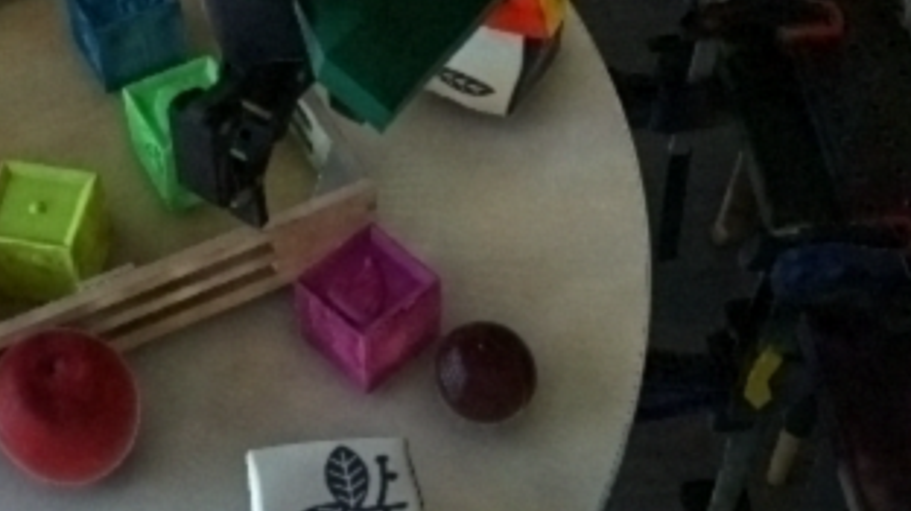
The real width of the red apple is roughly 3.0 in.
